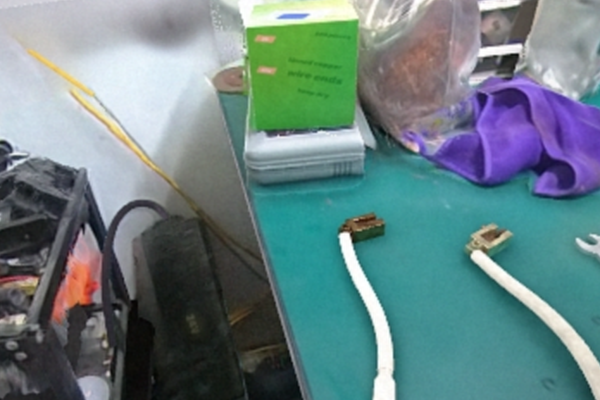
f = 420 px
Input: How wide is the green carton, so I know how far to open the claw in centimeters? Roughly is fine.
Output: 10
Input: If I drew a straight line from the grey plastic case near (269, 169) to the green carton near (314, 90), how long would it be in centimeters? Roughly is fine.
Output: 9
